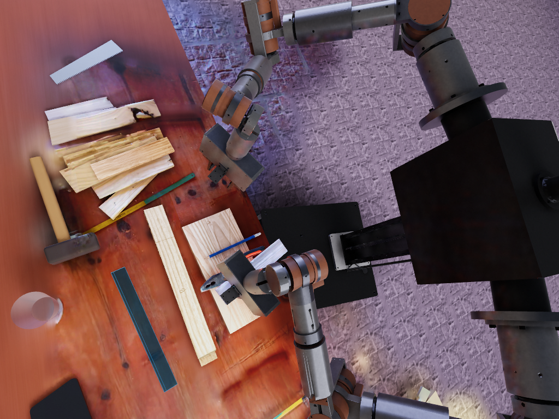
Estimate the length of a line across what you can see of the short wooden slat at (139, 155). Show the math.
True size ≈ 20.3 cm
Edges: (94, 172), (170, 144)
Apparent size = √((170 − 94)² + (172 − 144)²) = 81 px
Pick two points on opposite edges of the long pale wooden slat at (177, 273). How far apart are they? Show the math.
True size ≈ 39.5 cm
Edges: (153, 207), (206, 353)
Apparent size = √((206 − 153)² + (353 − 207)²) = 155 px
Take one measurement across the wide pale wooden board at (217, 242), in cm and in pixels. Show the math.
True size ≈ 14.5 cm
Edges: (192, 254), (241, 232)
Apparent size = √((241 − 192)² + (254 − 232)²) = 54 px
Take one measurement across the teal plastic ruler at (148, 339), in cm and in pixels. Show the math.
True size ≈ 31.3 cm
Edges: (117, 269), (170, 388)
Apparent size = √((170 − 117)² + (388 − 269)²) = 130 px
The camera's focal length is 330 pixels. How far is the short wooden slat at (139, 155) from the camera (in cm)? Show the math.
Distance from the camera = focal length × true size ÷ apparent size = 330 × 20.3 ÷ 81 = 82.7 cm
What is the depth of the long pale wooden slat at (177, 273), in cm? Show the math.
Distance from the camera = focal length × true size ÷ apparent size = 330 × 39.5 ÷ 155 = 84.1 cm
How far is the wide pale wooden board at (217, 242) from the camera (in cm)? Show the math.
Distance from the camera = focal length × true size ÷ apparent size = 330 × 14.5 ÷ 54 = 88.6 cm
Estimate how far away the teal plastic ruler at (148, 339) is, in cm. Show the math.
Distance from the camera = focal length × true size ÷ apparent size = 330 × 31.3 ÷ 130 = 79.5 cm
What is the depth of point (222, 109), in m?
0.565
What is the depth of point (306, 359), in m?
0.575
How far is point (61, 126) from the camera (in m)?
0.836
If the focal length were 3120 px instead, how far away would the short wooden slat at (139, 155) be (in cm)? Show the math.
Distance from the camera = focal length × true size ÷ apparent size = 3120 × 20.3 ÷ 81 = 781.9 cm
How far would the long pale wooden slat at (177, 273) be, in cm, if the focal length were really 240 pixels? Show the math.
Distance from the camera = focal length × true size ÷ apparent size = 240 × 39.5 ÷ 155 = 61.2 cm
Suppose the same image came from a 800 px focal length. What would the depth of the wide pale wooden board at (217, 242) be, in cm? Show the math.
Distance from the camera = focal length × true size ÷ apparent size = 800 × 14.5 ÷ 54 = 214.8 cm
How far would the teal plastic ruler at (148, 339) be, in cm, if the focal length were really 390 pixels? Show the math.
Distance from the camera = focal length × true size ÷ apparent size = 390 × 31.3 ÷ 130 = 93.9 cm
